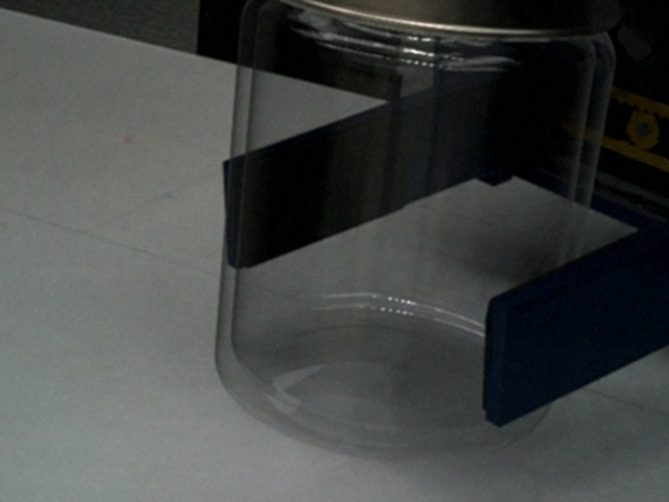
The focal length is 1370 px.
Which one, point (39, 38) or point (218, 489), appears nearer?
point (218, 489)

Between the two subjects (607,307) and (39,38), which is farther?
(39,38)

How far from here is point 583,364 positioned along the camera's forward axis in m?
0.272

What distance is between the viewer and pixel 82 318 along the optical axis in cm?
34.2

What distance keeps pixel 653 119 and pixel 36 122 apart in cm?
23.6

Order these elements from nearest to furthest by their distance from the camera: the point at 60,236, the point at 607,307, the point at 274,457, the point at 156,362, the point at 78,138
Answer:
the point at 607,307, the point at 274,457, the point at 156,362, the point at 60,236, the point at 78,138

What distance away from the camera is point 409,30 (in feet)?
0.781

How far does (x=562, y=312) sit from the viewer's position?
0.261 meters

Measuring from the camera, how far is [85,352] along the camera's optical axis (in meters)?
0.325

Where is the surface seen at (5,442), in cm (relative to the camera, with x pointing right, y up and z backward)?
(-6.8, -4.0, -28.4)

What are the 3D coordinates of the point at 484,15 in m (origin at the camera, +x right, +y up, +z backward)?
(0.026, 0.041, -0.238)

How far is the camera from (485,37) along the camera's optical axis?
9.38 inches

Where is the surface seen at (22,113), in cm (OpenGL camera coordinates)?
(-11.1, 4.9, -49.0)

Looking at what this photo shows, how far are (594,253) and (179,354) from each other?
4.31 inches

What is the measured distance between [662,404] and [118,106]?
0.841ft

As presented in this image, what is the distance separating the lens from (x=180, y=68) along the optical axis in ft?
1.872

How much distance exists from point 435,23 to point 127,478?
11.1 cm

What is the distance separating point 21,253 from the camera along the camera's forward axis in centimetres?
37.5

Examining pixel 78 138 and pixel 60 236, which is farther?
pixel 78 138

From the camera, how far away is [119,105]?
513mm

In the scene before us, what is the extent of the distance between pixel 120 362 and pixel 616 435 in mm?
117

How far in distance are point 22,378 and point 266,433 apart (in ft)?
0.190

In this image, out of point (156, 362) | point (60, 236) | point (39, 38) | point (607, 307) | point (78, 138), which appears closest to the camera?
point (607, 307)
